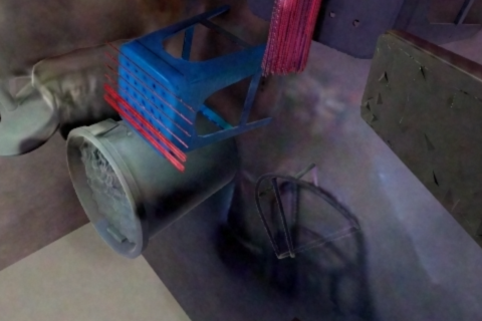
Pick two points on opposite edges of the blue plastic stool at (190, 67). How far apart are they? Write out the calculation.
Physical size ≈ 39.8 cm
Edge pixels: (174, 23), (219, 140)
Size in pixels = sqrt((219 - 174)^2 + (140 - 23)^2) = 125 px
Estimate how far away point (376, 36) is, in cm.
54.6
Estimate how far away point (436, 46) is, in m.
0.08
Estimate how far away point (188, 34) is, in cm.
127.2
